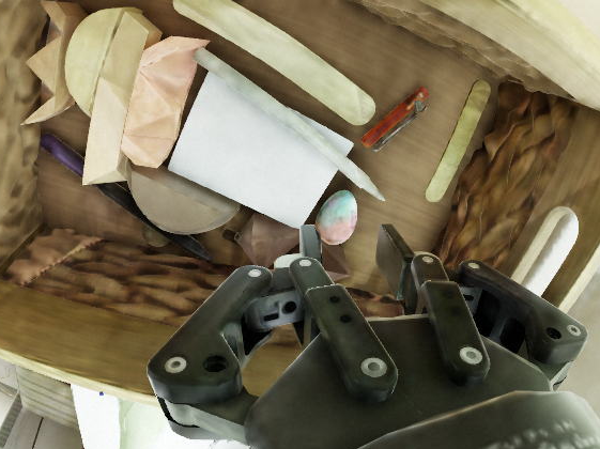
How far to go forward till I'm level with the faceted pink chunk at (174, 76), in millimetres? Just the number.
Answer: 24
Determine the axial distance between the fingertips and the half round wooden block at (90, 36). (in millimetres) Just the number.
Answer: 10
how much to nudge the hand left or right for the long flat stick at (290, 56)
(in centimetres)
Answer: left 2.6
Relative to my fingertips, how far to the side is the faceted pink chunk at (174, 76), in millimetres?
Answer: left 85
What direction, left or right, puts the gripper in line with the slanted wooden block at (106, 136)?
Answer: left
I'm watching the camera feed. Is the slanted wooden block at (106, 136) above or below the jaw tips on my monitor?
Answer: above
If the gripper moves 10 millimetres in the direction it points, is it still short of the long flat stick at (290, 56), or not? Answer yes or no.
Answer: yes
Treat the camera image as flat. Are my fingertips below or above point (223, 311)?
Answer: above
